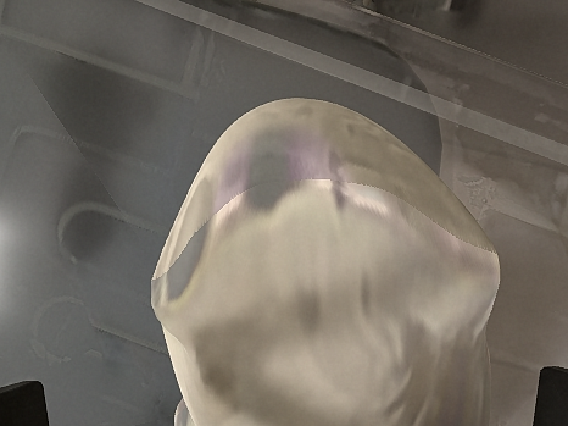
quick check: the surface at (377, 144) left or right of the tool tip
Answer:
Right.
Is the surface at (255, 380) still farther away than 4 centimetres along the line the tool tip is pointing?
Answer:
No.
Quick one: is the surface at (227, 327) leftward of the tool tip?
Answer:
Yes.
Please report the left/right offset of the surface at (255, 380) from the gripper.
Answer:
Left: 0.8 centimetres.
Please estimate how far the surface at (377, 144) lies ahead of the gripper tips along its pointing axis.
Answer:
6.2 centimetres.
Up or down from the gripper's aim in the wrist cam: how far to the surface at (227, 327)?
Answer:
Up: 0.5 centimetres.
